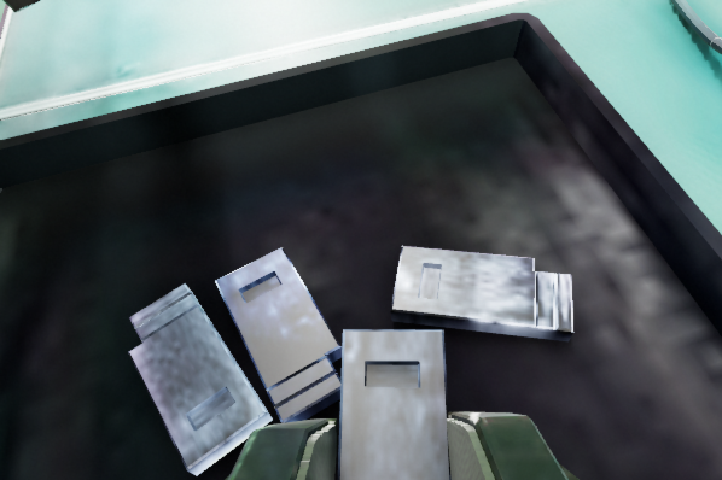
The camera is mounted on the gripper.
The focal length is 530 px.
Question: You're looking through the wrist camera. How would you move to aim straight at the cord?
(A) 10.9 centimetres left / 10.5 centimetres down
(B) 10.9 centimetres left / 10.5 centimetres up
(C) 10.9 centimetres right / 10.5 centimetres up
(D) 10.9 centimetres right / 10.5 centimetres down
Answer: (C)

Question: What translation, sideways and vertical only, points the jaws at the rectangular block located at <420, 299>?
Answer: 0.7 centimetres right / 1.9 centimetres up

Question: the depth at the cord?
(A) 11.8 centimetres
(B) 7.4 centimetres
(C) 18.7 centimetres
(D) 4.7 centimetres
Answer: (C)

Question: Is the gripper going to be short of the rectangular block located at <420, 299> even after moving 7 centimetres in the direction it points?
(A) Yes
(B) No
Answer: (B)

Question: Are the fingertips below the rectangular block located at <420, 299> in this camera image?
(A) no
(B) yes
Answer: (B)

